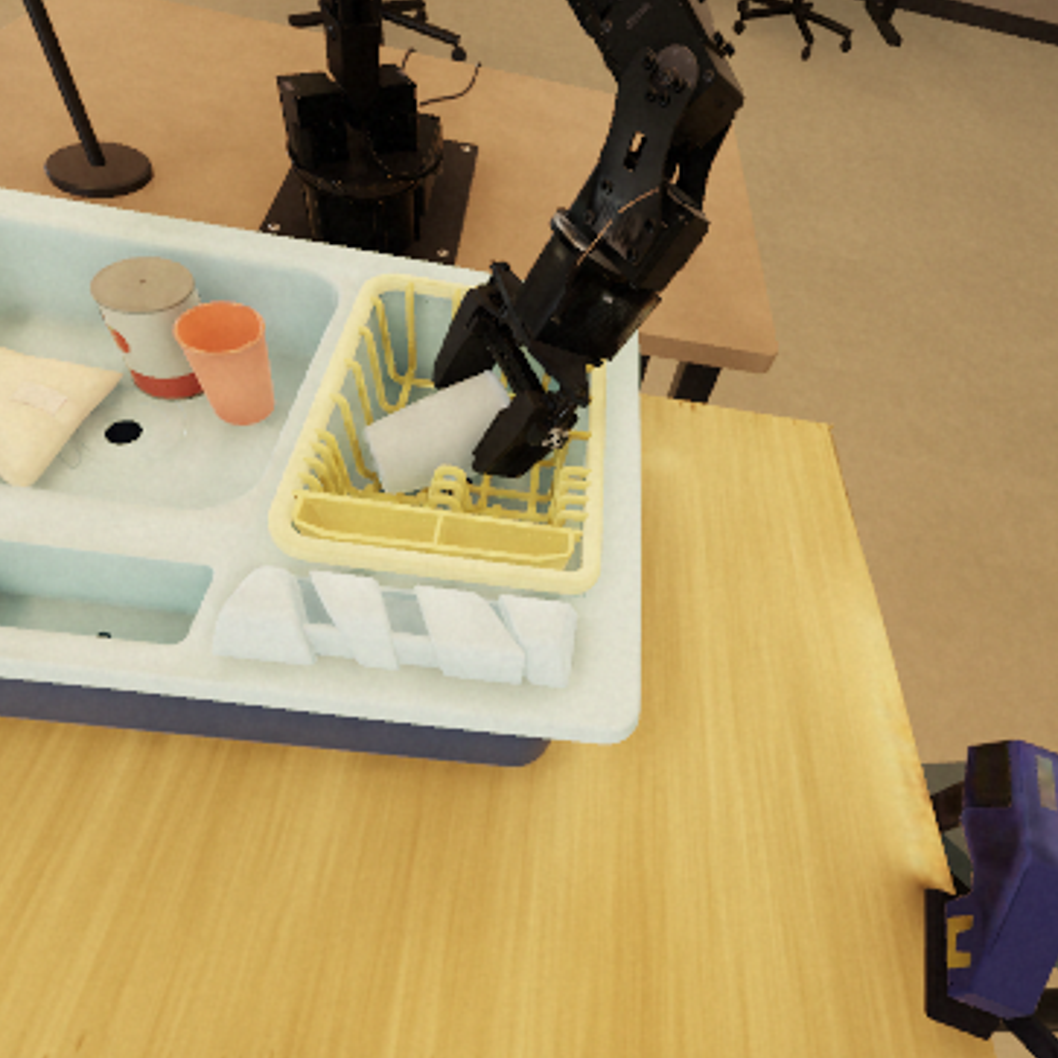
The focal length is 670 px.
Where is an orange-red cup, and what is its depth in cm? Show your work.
Location: (243, 365)
Opposite edges: (198, 379), (265, 343)
Apparent size = √((265 − 198)² + (379 − 343)²) = 76 px
Physical size ≈ 3.8 cm
Distance from the camera = focal length × physical size ÷ apparent size = 670 × 3.8 ÷ 76 = 33.5 cm
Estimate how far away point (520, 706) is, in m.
0.237
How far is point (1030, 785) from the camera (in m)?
0.272
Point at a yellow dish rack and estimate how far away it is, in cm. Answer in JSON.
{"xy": [537, 552], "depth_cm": 29.4}
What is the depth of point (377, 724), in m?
0.255
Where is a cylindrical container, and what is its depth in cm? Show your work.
Location: (141, 339)
Opposite edges: (144, 256), (148, 395)
Apparent size = √((148 − 144)² + (395 − 256)²) = 139 px
Physical size ≈ 7.1 cm
Distance from the camera = focal length × physical size ÷ apparent size = 670 × 7.1 ÷ 139 = 34.2 cm
